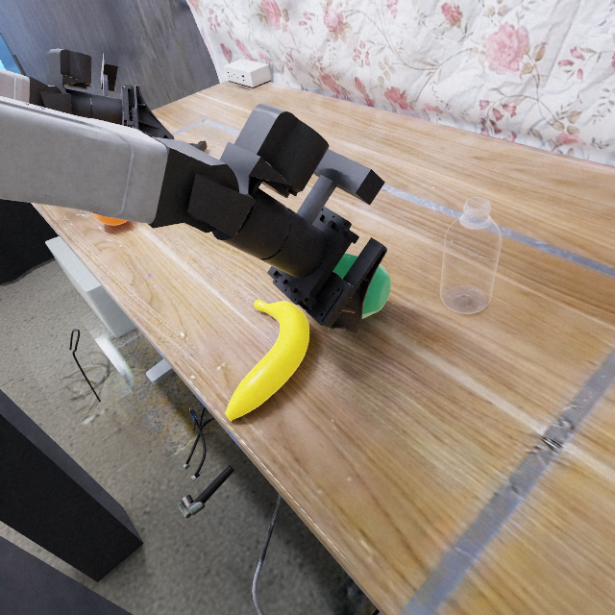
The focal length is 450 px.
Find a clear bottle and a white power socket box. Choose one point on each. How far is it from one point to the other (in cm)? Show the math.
Clear bottle: at (462, 268), depth: about 49.2 cm
White power socket box: at (238, 71), depth: about 127.5 cm
Gap across the image: about 72.8 cm
Depth gap = 127.5 - 49.2 = 78.3 cm
Total distance = sqrt(gap across the image^2 + depth gap^2) = sqrt(72.8^2 + 78.3^2) = 106.9 cm
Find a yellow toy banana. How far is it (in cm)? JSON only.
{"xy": [245, 403], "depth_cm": 46.9}
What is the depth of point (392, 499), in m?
0.399
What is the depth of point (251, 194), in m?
0.375
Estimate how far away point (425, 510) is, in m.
0.388
